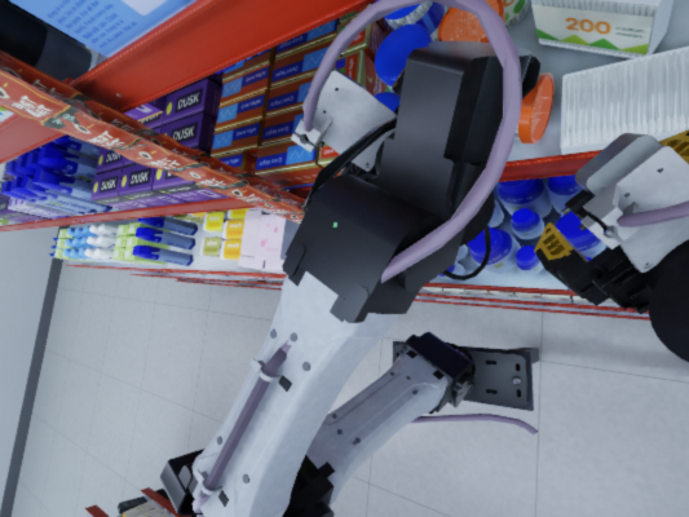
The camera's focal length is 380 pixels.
Query: The small box at (250, 238) vs the surface at (529, 362), which is nearer the lens?
A. the small box at (250, 238) B. the surface at (529, 362)
Result: B.
Query: The surface at (0, 146) and the surface at (531, 147): which is further from the camera?
A. the surface at (531, 147) B. the surface at (0, 146)
Result: B.
Query: Depth to the surface at (179, 189), please.
A. 46.5 centimeters B. 96.6 centimeters C. 67.0 centimeters D. 139.2 centimeters
Result: C.
Query: If you measured from the camera, would the surface at (544, 193) or the surface at (637, 405) be closer?
A. the surface at (637, 405) B. the surface at (544, 193)
Result: B.
